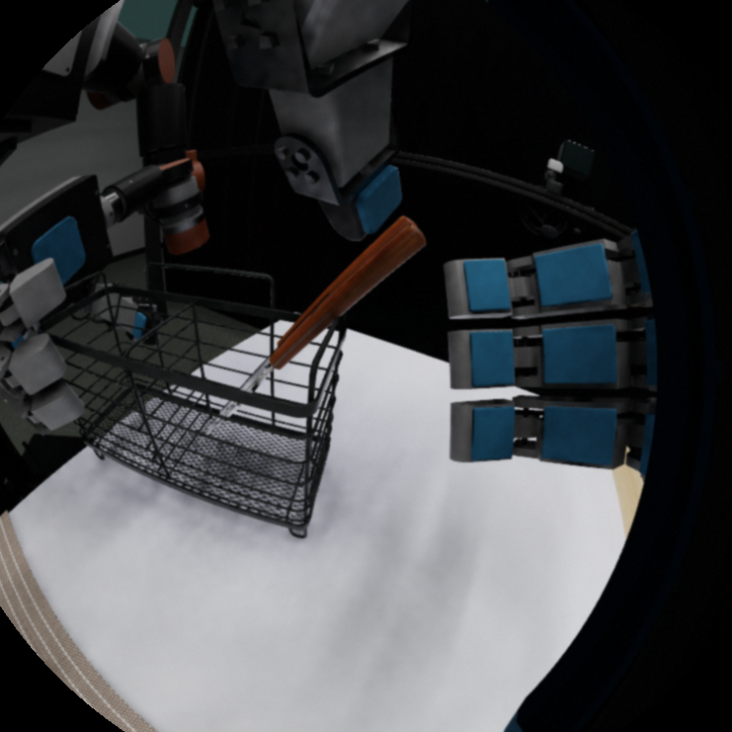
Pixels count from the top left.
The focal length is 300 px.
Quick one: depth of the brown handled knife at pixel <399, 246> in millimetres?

124

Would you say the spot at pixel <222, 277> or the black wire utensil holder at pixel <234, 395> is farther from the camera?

spot at pixel <222, 277>

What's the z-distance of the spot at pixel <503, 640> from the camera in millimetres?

128

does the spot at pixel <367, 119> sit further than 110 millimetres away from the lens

Nope.

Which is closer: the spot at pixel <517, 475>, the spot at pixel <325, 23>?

spot at pixel <325, 23>

